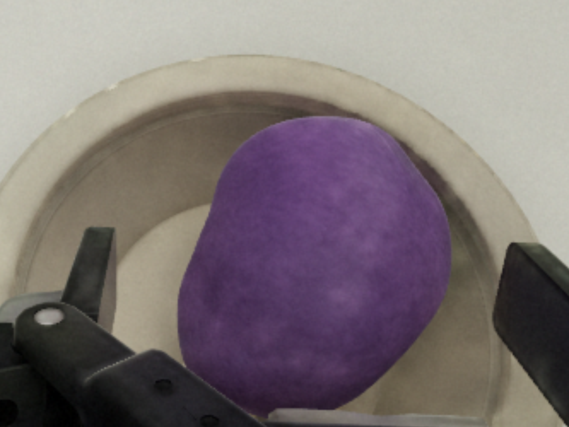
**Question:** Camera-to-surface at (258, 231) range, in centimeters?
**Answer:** 17 centimetres

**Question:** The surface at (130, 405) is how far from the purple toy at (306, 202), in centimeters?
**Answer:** 9 centimetres

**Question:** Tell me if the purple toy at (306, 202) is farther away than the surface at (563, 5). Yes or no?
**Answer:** No

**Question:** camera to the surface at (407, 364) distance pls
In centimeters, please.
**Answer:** 22 centimetres

